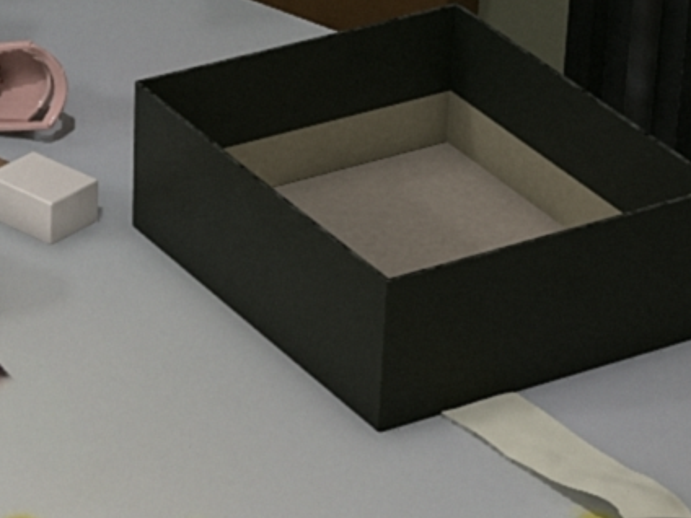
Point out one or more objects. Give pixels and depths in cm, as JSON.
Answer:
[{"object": "black box", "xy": [427, 212], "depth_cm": 178.2}, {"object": "white block brown cylinder", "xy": [26, 181], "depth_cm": 175.0}, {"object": "pink clamp", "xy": [17, 82], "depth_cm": 183.3}]

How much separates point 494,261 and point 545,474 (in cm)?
8.7

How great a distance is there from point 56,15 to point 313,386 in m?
0.351

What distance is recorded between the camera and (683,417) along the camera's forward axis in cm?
164.7

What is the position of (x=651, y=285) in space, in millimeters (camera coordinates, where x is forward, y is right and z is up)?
(1673, 122, -11)

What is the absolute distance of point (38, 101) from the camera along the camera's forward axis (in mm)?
1828

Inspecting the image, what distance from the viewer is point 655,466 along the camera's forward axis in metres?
1.614

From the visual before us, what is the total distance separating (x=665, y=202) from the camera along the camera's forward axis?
1.657 metres

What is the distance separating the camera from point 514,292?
1631 mm

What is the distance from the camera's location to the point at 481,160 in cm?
181.9

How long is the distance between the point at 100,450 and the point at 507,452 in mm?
158

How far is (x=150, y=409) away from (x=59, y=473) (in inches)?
2.35

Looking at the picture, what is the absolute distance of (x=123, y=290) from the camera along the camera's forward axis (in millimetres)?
1714

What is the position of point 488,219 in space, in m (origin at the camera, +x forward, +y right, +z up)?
(1.779, 0.061, 0.017)

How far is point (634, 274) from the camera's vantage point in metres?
1.664
